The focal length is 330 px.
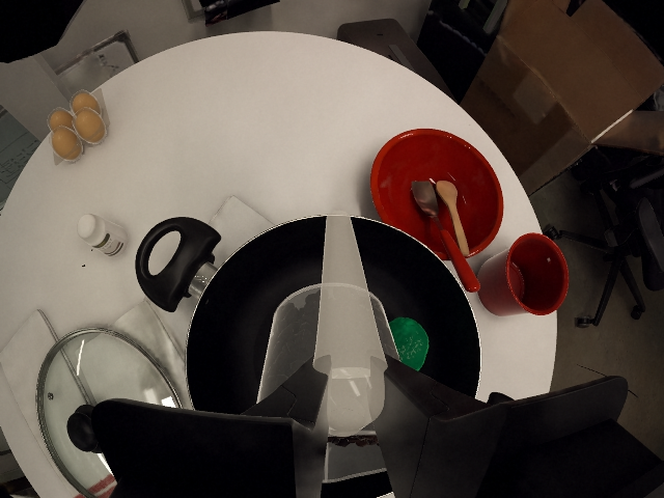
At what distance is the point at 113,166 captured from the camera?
0.39 metres

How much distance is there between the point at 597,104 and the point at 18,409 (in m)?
1.02

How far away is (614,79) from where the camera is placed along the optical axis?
33.0 centimetres

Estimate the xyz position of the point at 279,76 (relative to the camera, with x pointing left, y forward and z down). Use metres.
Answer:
(0.079, 0.440, -0.260)

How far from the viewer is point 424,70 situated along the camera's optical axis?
874mm

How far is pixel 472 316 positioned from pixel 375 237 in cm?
11.4

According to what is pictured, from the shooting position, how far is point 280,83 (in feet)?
1.43

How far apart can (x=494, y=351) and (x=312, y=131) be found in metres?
0.36

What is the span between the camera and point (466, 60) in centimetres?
84.2

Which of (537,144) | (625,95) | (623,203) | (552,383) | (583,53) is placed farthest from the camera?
(552,383)

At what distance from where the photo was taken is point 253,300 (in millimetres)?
338

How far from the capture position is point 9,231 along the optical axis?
349 millimetres

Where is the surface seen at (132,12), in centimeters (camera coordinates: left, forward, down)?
(54.5, 60.5, -64.4)

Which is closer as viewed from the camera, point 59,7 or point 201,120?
point 59,7

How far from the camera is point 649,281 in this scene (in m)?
0.72

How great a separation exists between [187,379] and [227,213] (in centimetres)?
20.8

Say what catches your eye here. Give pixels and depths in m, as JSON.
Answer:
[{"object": "desk chair", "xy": [643, 208], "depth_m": 0.650}, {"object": "white salt shaker", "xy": [89, 229], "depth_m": 0.290}, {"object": "small wooden spoon", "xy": [450, 197], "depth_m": 0.371}, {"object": "clear measuring cup", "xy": [339, 348], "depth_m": 0.084}, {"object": "red handled utensil", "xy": [422, 196], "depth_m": 0.387}, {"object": "red mug", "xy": [512, 292], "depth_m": 0.288}]

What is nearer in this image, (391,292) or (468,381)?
(468,381)
